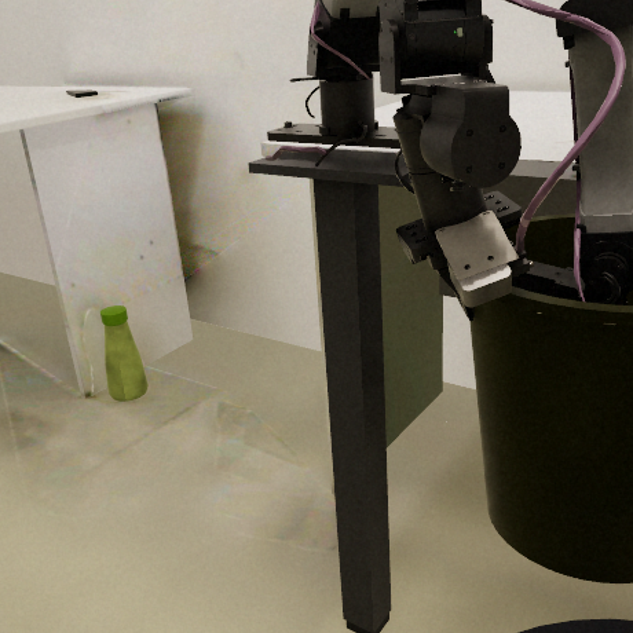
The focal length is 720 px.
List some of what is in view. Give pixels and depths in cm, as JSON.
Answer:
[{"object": "green bottle", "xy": [123, 354], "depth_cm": 181.1}]

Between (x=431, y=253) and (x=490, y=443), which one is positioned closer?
(x=431, y=253)

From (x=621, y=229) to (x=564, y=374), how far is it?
0.159m

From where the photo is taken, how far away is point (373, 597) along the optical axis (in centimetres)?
107.0

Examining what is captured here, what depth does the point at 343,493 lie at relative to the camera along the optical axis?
101.7 cm

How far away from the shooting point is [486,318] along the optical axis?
65.4 centimetres

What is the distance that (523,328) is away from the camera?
611 millimetres

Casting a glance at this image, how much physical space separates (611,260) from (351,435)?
1.430ft

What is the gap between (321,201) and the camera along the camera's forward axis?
2.790 ft

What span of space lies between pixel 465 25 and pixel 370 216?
32.7cm

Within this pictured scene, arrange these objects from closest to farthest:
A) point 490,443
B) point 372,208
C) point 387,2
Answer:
point 387,2 < point 490,443 < point 372,208

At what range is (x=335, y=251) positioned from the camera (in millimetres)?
866

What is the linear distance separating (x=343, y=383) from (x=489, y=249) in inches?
15.73

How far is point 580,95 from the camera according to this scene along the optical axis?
0.643 m

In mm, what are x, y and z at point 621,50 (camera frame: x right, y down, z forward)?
(211, -184, 494)

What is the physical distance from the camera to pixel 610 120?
63.7 cm

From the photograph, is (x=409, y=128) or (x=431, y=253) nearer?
(x=409, y=128)

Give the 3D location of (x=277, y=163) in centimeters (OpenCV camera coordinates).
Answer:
(-4.6, -18.2, 85.0)
